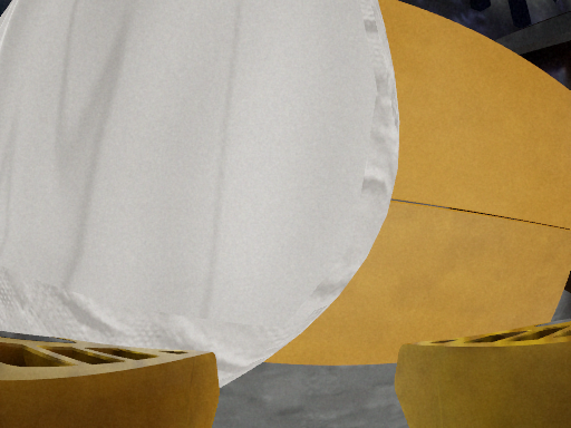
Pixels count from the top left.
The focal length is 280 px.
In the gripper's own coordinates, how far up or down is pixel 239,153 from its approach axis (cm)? up by 8.0
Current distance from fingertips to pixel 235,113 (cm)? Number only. 14.4
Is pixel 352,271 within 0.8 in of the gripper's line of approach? no
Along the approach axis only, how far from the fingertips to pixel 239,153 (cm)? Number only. 9.4
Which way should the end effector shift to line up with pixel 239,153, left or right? left
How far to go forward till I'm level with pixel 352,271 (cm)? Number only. 9.5
